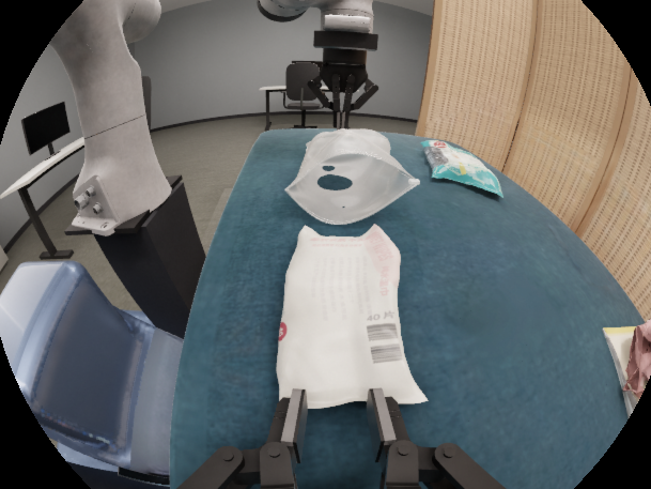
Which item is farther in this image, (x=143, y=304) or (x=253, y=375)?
(x=143, y=304)

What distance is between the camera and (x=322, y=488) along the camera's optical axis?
87 mm

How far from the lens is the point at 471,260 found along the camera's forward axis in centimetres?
24.6

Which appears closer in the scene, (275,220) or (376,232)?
(376,232)

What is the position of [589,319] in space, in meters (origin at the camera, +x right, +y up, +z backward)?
(0.346, -0.102, -0.161)

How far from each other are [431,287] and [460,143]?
88.7cm

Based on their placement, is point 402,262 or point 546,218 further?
point 546,218

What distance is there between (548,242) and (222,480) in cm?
49.7

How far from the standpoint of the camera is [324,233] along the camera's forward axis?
0.272m

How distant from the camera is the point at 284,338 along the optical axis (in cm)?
14.8

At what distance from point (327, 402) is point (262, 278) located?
0.127m

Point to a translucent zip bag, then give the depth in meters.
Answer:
[359,159], 0.436 meters

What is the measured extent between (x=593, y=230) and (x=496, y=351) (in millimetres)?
787

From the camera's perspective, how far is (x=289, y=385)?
0.129 metres

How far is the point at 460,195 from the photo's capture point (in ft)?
1.252

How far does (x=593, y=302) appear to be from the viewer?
0.589ft

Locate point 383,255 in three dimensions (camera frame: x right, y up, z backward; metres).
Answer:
(0.048, -0.009, -0.194)

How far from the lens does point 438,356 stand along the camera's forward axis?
0.519ft
